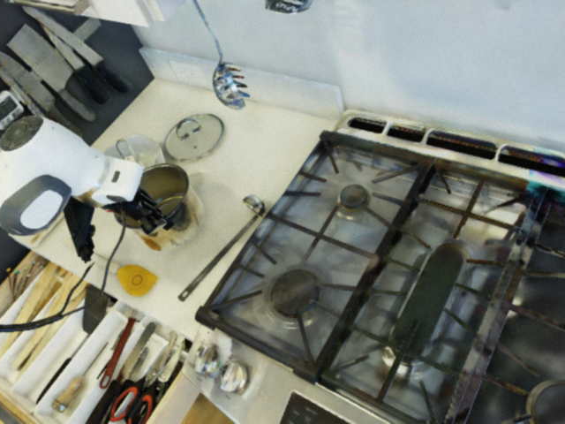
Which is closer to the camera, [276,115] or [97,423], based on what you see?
[97,423]

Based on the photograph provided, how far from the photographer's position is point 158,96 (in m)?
1.516

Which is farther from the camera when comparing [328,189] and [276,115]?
[276,115]

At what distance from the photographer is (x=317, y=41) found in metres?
1.106

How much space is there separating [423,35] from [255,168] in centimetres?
49.7

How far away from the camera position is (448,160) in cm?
103.3

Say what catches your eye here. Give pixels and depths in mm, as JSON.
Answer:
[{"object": "spatula", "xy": [129, 276], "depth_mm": 1129}, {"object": "timer", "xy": [2, 109], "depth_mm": 1198}, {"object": "black stove grate", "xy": [310, 374], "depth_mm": 850}, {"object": "pot lid", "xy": [183, 140], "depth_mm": 1333}, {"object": "kitchen scissors", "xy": [143, 397], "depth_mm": 1077}]

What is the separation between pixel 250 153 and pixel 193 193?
0.250 m

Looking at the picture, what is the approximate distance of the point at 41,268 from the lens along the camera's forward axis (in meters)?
1.404

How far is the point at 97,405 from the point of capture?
3.664 ft

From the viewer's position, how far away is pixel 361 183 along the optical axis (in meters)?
1.115

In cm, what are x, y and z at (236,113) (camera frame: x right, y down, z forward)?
(-12.7, -27.0, 137.7)

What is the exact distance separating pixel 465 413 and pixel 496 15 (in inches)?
25.22

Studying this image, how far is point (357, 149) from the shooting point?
1.127 m

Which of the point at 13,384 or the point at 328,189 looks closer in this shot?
the point at 328,189

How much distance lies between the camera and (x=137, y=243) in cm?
119.5

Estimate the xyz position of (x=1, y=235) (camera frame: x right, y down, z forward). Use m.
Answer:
(-0.731, 0.061, 1.318)

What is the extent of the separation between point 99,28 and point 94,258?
640 millimetres
